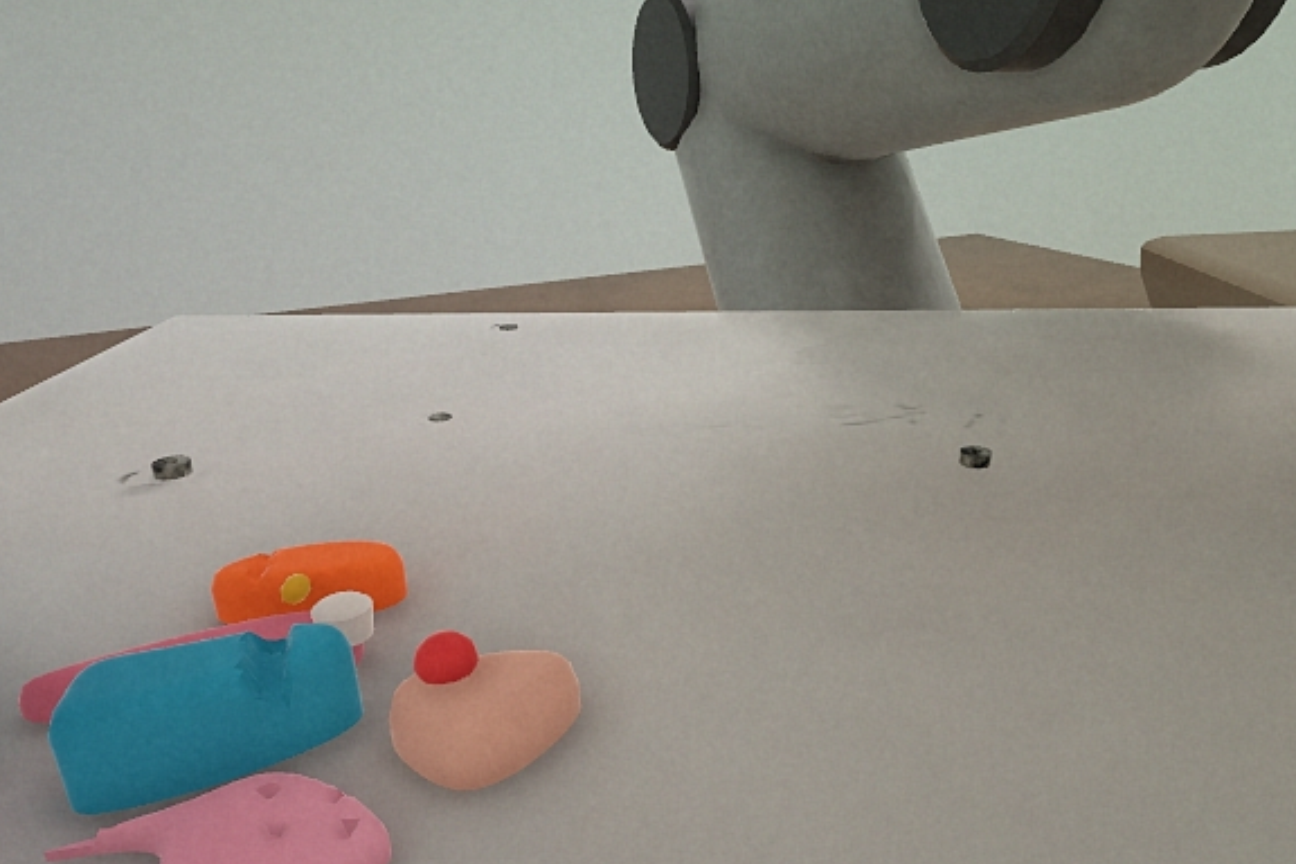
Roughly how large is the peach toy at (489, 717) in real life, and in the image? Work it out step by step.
Physical size ≈ 3.2 cm
Edge pixels: (394, 697), (562, 733)
Apparent size = √((562 - 394)² + (733 - 697)²) = 172 px
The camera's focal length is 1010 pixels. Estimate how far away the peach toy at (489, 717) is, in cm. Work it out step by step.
Distance = focal length · physical size / apparent size = 1010 · 3.2 / 172 = 18.8 cm
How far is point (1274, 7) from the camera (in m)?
0.476
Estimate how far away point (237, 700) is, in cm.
18.3
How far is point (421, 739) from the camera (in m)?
0.186
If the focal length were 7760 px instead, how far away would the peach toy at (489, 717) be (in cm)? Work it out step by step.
Distance = focal length · physical size / apparent size = 7760 · 3.2 / 172 = 144.4 cm
